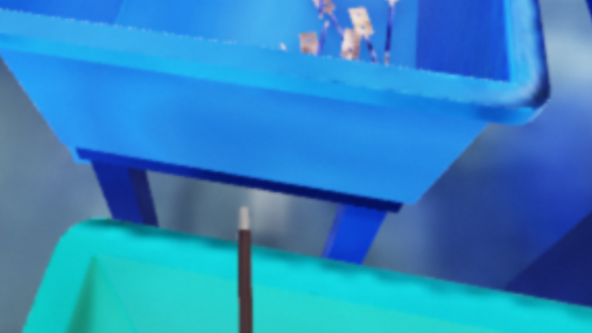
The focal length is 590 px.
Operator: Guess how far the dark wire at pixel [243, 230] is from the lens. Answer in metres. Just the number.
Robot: 0.158
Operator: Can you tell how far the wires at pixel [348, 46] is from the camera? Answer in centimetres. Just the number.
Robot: 47.1
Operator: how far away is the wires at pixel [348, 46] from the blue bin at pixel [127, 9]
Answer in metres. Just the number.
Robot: 0.189
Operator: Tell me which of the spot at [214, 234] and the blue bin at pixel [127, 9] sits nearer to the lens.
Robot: blue bin at pixel [127, 9]
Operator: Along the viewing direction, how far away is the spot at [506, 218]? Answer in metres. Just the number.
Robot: 0.861
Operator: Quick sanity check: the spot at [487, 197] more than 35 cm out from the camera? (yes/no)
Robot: yes
